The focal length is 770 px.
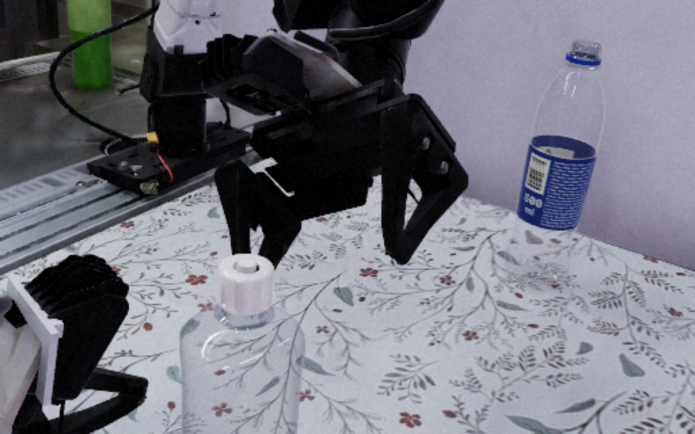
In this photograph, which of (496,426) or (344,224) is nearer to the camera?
(496,426)

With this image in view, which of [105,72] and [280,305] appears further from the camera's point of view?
[105,72]

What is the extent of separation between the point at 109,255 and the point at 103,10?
0.526m

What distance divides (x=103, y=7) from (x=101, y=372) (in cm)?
83.8

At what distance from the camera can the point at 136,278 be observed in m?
0.698

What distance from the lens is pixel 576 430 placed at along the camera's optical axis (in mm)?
567

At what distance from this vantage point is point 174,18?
0.790 meters

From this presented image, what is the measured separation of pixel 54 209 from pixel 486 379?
0.477 metres

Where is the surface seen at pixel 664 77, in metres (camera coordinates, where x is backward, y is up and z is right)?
(-0.808, 0.146, 0.332)

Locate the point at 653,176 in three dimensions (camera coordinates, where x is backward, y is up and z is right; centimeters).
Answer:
(-84.7, 4.4, 33.6)

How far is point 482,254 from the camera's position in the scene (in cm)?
80.0

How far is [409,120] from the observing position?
0.396m

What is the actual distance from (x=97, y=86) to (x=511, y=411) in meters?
0.833

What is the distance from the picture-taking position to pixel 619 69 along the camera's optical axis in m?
0.829

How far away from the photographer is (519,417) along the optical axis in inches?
22.63

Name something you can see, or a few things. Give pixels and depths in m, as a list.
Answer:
- white bottle cap [253, 285]: 0.366 m
- clear bottle [549, 197]: 0.698 m

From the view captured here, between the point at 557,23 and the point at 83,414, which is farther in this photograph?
the point at 557,23

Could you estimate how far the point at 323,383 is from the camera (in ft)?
1.934
